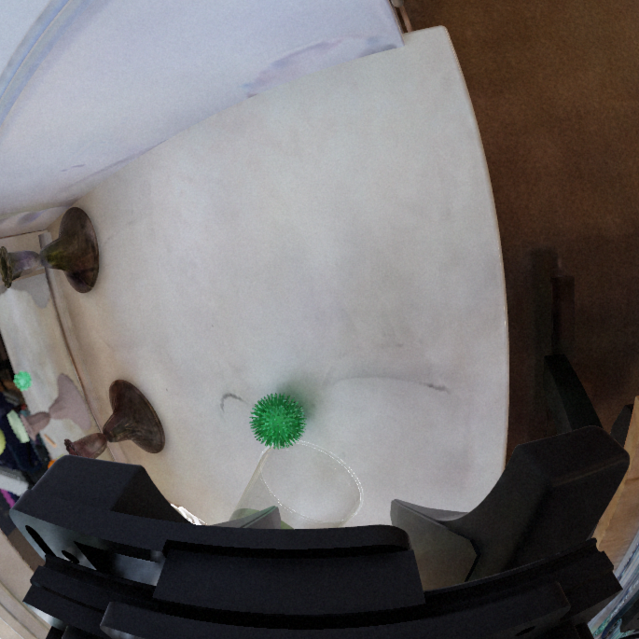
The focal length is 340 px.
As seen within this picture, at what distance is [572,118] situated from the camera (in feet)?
2.243

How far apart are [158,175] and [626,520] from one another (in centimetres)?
59.4

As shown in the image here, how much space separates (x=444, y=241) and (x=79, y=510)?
18.1 centimetres

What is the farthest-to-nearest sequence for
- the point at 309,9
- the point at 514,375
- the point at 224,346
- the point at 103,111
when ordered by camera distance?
1. the point at 514,375
2. the point at 224,346
3. the point at 103,111
4. the point at 309,9

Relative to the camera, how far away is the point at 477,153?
0.149 m

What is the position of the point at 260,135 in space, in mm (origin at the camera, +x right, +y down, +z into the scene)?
(-37, -114, 190)

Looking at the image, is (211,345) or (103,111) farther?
(211,345)

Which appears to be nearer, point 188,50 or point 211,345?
point 188,50

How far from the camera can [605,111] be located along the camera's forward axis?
0.625 metres

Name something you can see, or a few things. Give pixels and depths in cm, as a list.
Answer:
- dark candlestick holder (146, 431): 31.9 cm
- green spiky ball (275, 415): 21.8 cm

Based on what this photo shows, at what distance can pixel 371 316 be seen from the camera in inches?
7.83

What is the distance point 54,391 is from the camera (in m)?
0.323

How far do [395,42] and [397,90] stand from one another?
2.9 centimetres

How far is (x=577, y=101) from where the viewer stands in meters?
0.655

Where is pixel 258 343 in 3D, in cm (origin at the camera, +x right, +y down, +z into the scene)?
(-4.2, 1.7, 23.7)

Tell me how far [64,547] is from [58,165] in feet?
0.860

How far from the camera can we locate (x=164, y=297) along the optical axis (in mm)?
263

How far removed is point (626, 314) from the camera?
2.544 feet
